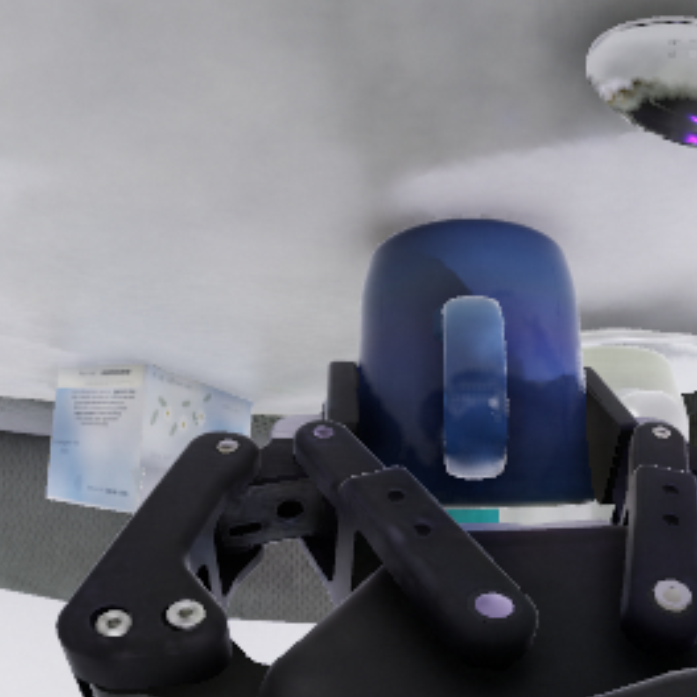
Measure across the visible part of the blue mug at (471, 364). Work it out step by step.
True span ≈ 5.4 cm
Edges: (359, 372), (583, 357)
Span in pixels = √((583 − 359)² + (372 − 357)²) = 225 px
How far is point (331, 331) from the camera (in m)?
0.253
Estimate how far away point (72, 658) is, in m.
0.069
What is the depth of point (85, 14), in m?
0.078
